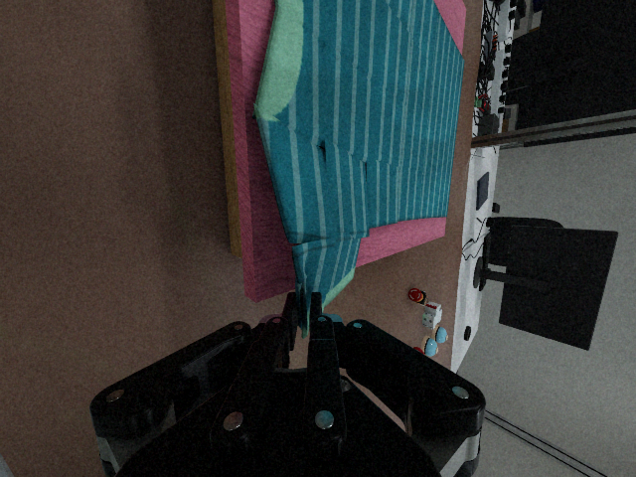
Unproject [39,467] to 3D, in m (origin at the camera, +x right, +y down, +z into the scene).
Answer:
(-0.215, 0.177, 0.169)

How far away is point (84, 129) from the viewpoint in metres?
0.17

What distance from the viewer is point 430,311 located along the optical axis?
0.73 meters

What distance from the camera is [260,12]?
0.15 metres

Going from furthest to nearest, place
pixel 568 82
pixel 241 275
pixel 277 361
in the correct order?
pixel 568 82, pixel 241 275, pixel 277 361

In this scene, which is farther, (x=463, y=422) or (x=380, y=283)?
(x=380, y=283)

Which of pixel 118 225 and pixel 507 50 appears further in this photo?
pixel 507 50

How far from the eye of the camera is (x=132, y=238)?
192 mm

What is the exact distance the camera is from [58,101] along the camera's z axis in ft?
0.51

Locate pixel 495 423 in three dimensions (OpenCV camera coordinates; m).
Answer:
(0.794, 0.830, 0.983)

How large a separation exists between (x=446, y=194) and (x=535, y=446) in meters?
1.21

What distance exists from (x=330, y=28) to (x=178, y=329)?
31.7cm

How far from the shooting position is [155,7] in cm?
18.4

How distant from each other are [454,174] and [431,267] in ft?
1.15

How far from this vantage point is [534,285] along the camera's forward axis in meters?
1.16

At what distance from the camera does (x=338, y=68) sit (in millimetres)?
198

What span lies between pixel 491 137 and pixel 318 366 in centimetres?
104.4

